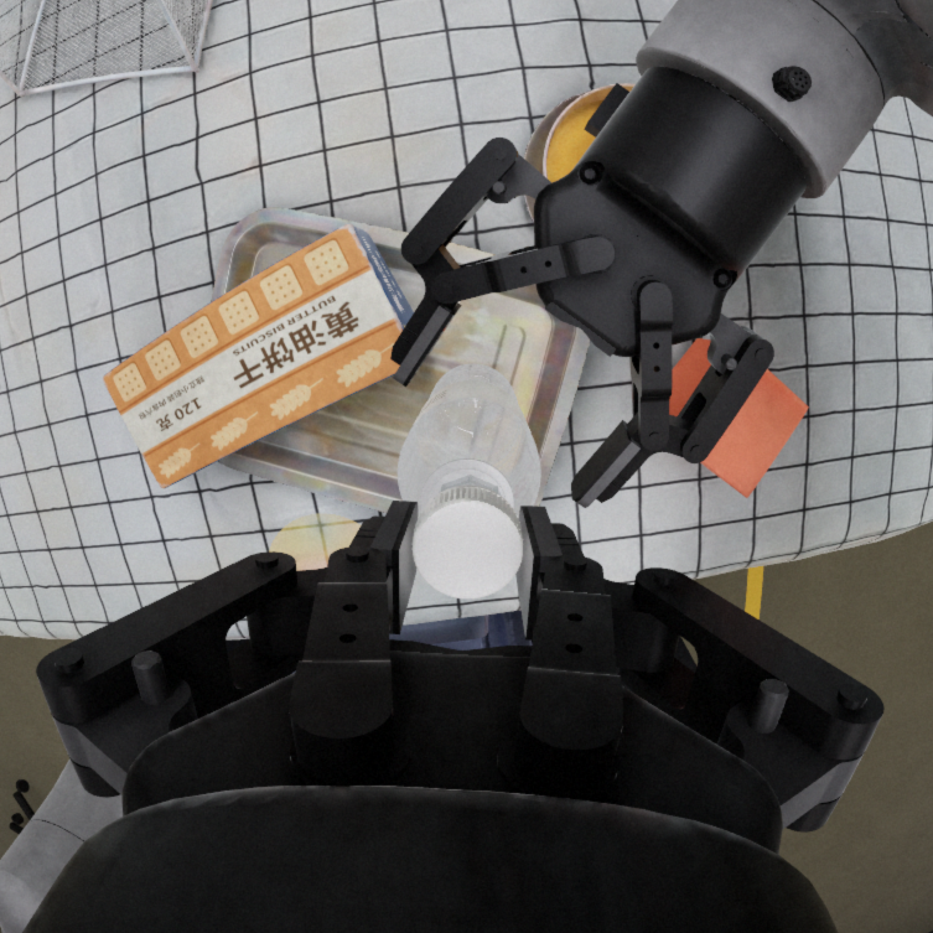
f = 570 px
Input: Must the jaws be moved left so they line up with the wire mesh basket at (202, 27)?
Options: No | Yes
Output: Yes
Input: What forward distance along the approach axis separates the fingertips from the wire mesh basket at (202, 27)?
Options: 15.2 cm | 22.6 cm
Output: 22.6 cm
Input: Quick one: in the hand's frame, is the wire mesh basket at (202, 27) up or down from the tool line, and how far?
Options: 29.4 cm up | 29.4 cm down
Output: 29.4 cm up
